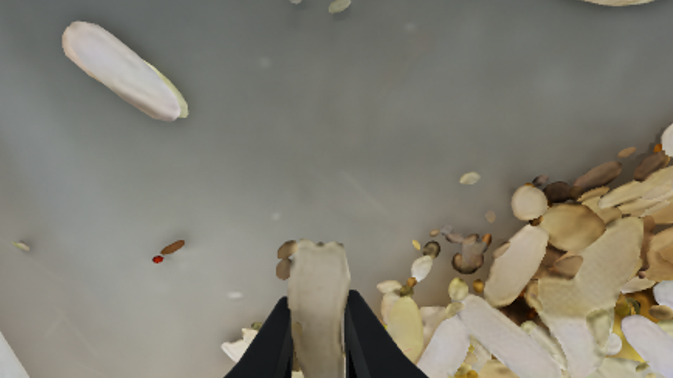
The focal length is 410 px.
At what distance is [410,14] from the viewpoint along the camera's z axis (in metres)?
0.128

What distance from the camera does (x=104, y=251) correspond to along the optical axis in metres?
0.168

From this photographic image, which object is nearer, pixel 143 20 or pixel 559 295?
pixel 143 20

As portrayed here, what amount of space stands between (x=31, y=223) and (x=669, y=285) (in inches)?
10.05

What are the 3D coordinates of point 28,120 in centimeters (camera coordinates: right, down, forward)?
(-10.9, -2.4, 14.0)

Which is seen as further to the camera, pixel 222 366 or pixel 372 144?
pixel 222 366

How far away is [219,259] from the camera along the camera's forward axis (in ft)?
0.561

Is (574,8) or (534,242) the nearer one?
(574,8)

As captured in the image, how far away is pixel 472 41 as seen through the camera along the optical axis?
132mm

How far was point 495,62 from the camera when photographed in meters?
0.136

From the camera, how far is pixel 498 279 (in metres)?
0.162

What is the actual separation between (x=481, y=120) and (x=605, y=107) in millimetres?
43

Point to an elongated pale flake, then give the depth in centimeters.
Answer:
[152,99], 13.6 centimeters

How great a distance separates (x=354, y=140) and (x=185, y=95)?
6.1cm

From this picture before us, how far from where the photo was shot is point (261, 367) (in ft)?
0.240

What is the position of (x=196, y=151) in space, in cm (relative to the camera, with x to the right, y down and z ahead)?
(-5.2, -1.4, 14.8)

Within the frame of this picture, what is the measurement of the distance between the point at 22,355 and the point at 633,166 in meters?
0.283

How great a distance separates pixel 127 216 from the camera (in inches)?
6.30
